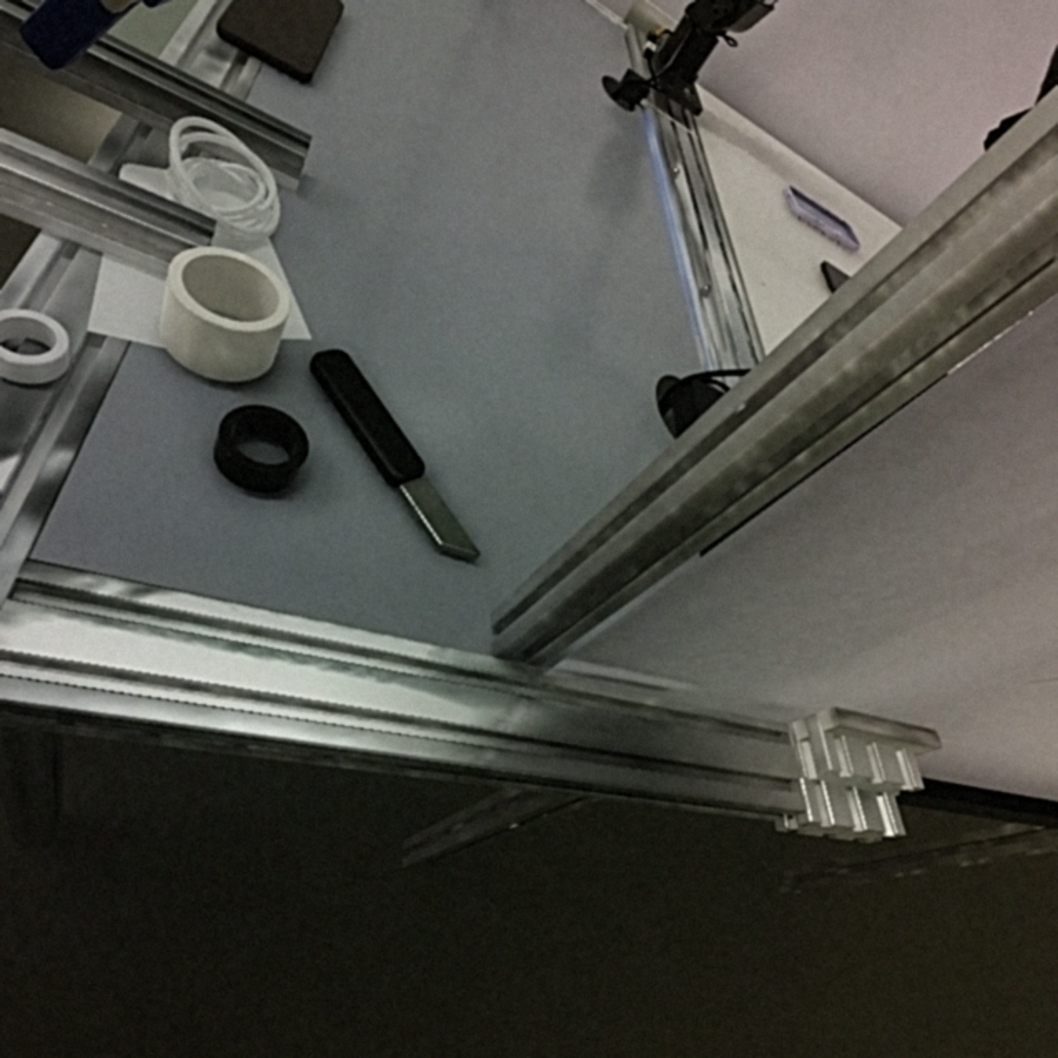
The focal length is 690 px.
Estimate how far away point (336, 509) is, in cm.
37.1
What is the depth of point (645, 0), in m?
1.097
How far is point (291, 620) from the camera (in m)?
0.321
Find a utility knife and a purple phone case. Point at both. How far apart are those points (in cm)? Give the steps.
Utility knife: at (422, 495), depth ≈ 39.4 cm
Purple phone case: at (839, 230), depth ≈ 114.5 cm
Offset across the image ≈ 75.1 cm
Depth offset = 114.5 - 39.4 = 75.1 cm
Straight-line distance = √(offset across the image² + depth offset²) = √(75.1² + 75.1²) = 106.2 cm
